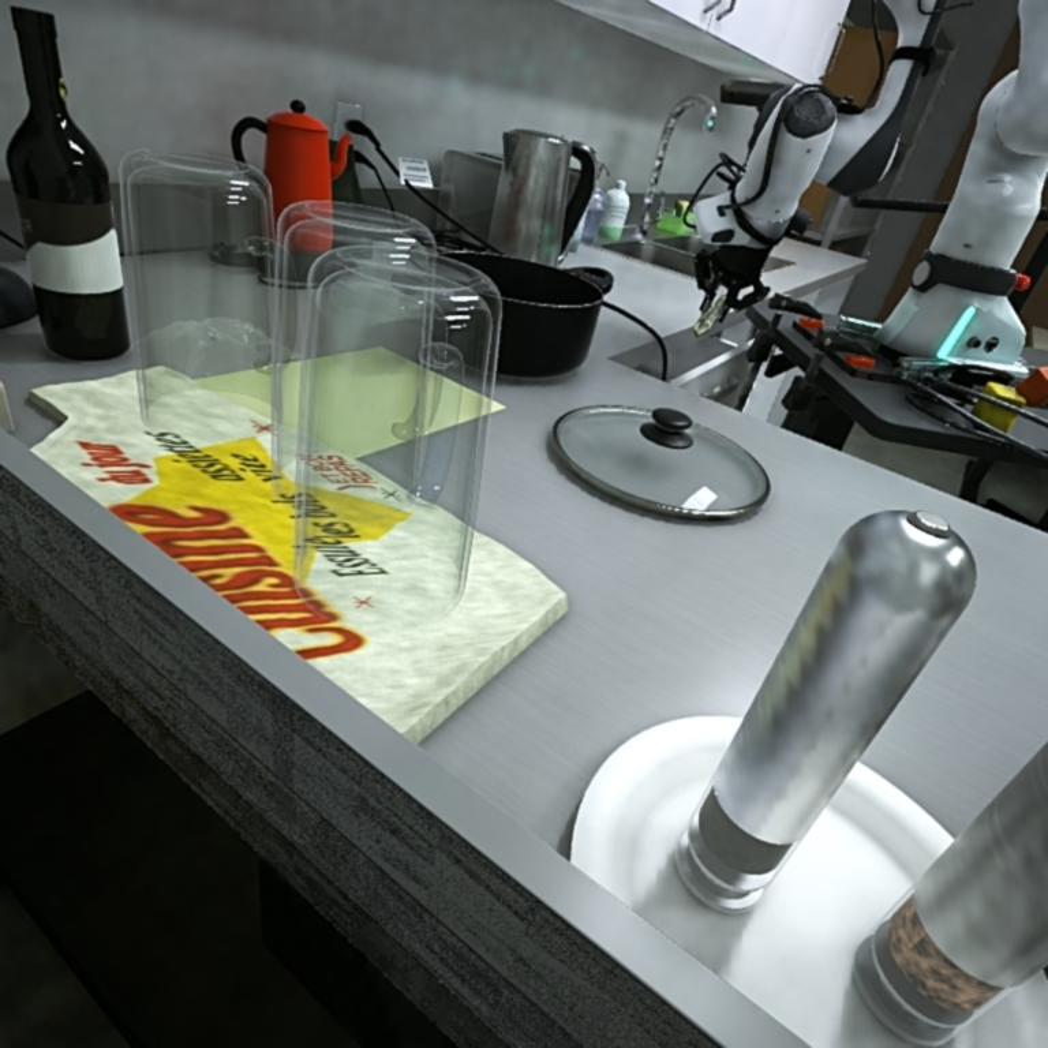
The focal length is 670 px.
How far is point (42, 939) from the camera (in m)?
1.041
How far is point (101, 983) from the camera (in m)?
0.922
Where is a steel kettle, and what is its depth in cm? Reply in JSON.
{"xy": [536, 156], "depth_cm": 118.0}
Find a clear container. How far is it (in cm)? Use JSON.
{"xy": [217, 335], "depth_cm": 53.7}
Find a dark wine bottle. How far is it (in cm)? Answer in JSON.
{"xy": [52, 190], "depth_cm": 59.3}
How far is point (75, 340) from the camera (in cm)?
66.6
